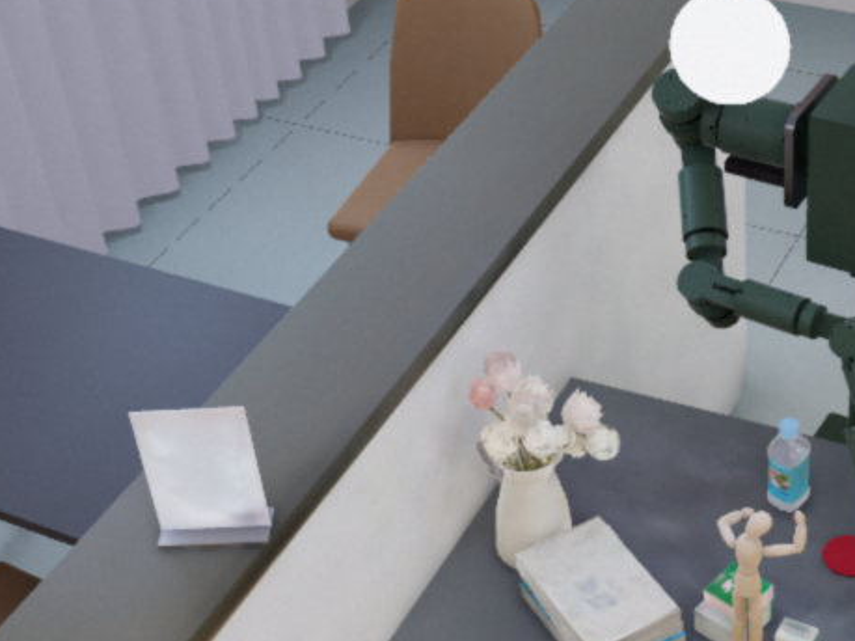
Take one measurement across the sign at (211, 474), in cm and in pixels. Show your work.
Actual size ≈ 14.9 cm
Edge pixels: (151, 488), (257, 464)
Size in pixels = sqrt((257 - 151)^2 + (488 - 464)^2) = 109 px
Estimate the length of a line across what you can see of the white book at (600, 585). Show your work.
Actual size ≈ 15.7 cm
Edge pixels: (557, 620), (634, 558)
Size in pixels = sqrt((634 - 557)^2 + (620 - 558)^2) = 99 px
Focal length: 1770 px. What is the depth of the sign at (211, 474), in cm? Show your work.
Depth = focal length * actual size / size in pixels = 1770 * 14.9 / 109 = 242.0 cm
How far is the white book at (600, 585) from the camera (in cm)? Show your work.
Depth = focal length * actual size / size in pixels = 1770 * 15.7 / 99 = 280.7 cm
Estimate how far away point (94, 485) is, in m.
3.08
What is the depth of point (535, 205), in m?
2.91
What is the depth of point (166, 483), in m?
2.31
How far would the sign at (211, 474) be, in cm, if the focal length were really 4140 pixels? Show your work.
Depth = focal length * actual size / size in pixels = 4140 * 14.9 / 109 = 565.9 cm
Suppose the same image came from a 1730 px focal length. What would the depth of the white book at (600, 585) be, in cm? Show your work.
Depth = focal length * actual size / size in pixels = 1730 * 15.7 / 99 = 274.4 cm
